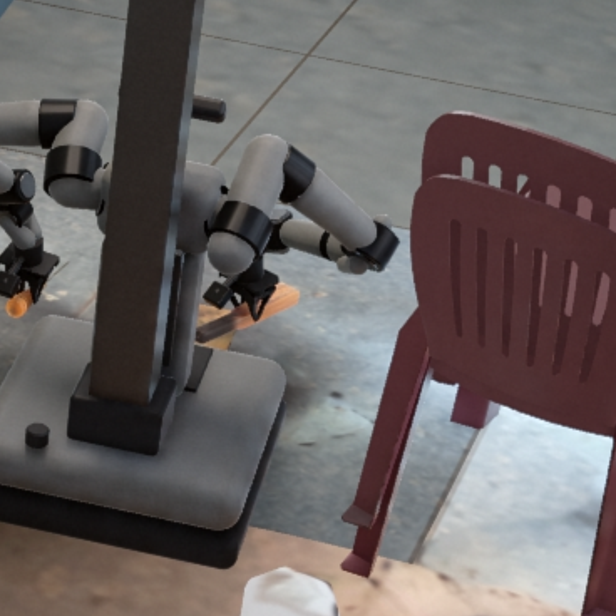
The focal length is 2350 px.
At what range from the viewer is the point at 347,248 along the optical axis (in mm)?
4053

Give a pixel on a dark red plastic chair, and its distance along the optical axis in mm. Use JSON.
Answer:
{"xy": [476, 402], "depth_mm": 4471}

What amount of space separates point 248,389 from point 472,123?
2.872 ft

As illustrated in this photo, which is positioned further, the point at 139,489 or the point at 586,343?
the point at 139,489

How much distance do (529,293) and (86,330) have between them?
0.99 metres

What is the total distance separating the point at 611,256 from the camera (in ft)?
11.39

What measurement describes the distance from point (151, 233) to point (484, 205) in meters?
0.56

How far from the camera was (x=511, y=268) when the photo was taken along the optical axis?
3616mm

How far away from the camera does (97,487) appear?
389.9cm

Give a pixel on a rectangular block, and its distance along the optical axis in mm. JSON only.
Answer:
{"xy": [235, 317], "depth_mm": 4446}

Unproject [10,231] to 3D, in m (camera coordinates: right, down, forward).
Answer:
(-0.544, -0.139, 4.294)

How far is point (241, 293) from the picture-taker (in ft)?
14.52

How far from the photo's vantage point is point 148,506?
12.793ft

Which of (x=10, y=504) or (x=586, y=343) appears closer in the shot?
(x=586, y=343)

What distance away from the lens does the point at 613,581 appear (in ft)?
12.66

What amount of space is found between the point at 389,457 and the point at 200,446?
321 millimetres

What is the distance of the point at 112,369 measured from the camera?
3.88 m

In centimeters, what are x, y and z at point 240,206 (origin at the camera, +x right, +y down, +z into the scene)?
(-11.2, -16.7, 386.0)
